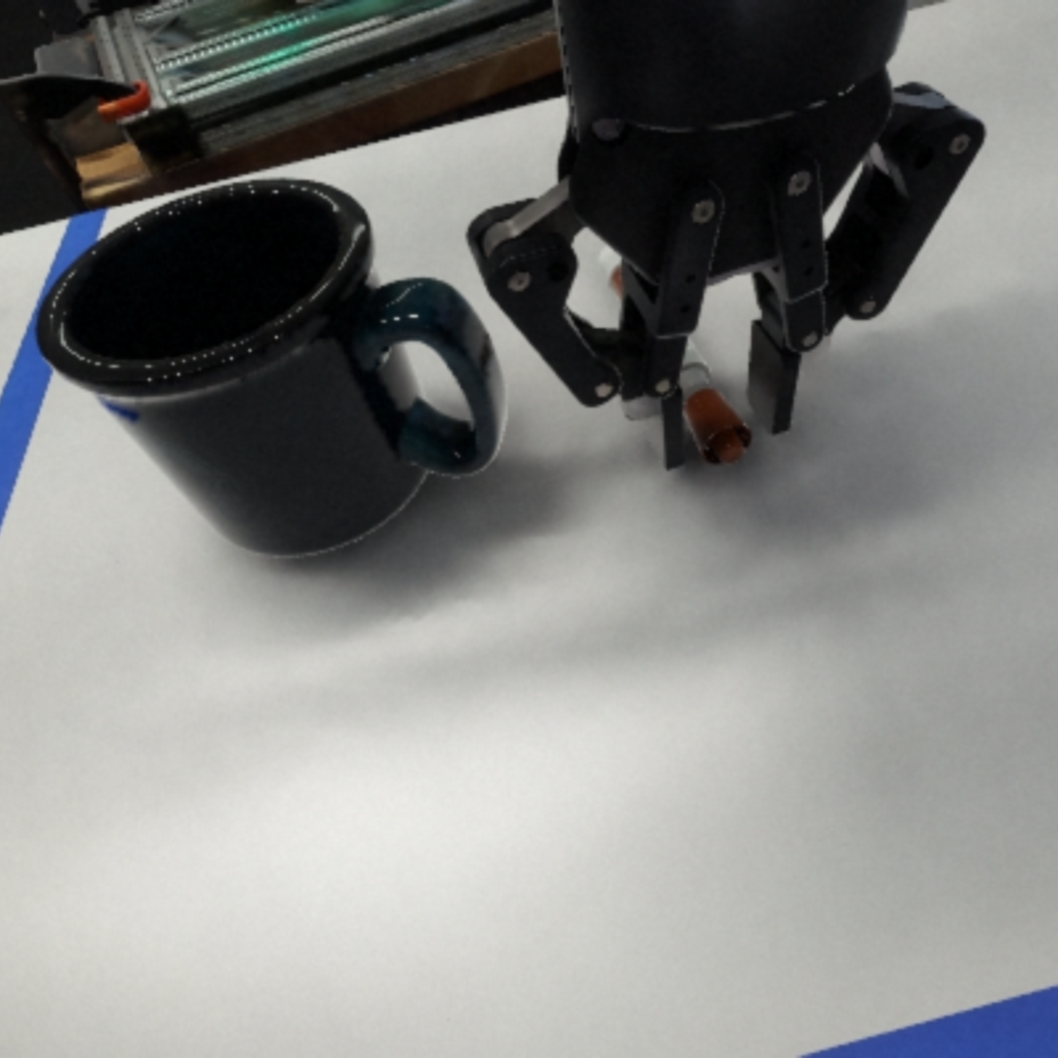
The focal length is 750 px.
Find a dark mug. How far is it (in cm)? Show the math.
Pixel: (244, 419)
Endpoints: (166, 477), (376, 267)
Size in the image = sqrt((376 - 166)^2 + (477 - 267)^2) = 297 px
True size ≈ 9.4 cm
Distance = focal length * true size / size in the image = 750 * 9.4 / 297 = 23.7 cm
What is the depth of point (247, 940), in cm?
19.8
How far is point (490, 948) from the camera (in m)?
0.189
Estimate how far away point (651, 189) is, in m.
0.180
